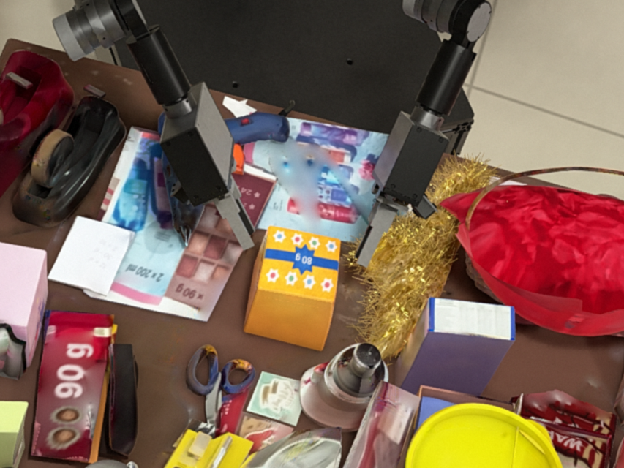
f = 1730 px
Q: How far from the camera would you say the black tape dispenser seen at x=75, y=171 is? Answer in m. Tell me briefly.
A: Somewhere near 2.07 metres.
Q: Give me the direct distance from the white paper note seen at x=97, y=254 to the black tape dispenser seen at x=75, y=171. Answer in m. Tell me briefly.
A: ~0.10 metres
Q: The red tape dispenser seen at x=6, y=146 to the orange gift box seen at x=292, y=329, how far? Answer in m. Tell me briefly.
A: Approximately 0.41 metres.
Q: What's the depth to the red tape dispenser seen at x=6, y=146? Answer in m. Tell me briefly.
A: It's roughly 2.07 metres from the lens.
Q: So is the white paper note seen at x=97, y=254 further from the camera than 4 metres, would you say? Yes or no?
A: no
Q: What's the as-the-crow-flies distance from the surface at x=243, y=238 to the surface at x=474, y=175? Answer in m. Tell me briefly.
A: roughly 0.36 metres
